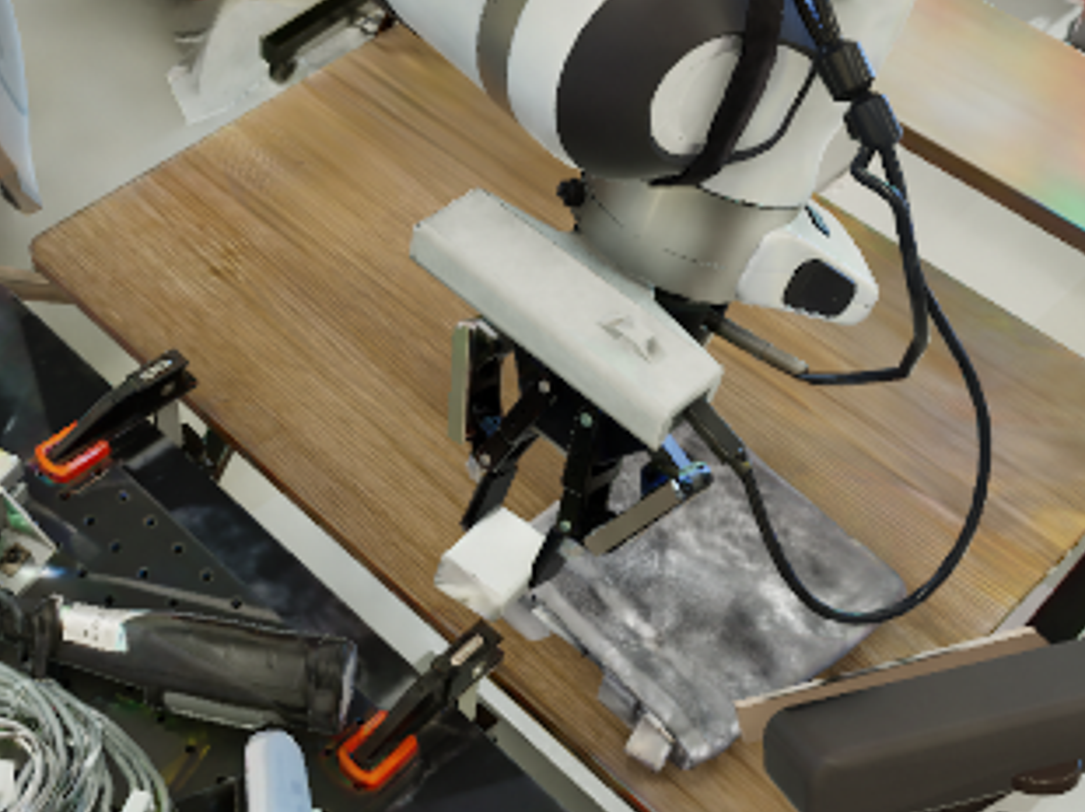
1. Is the breadth of the white charger at (491, 582) smaller than 39 millimeters?
No.
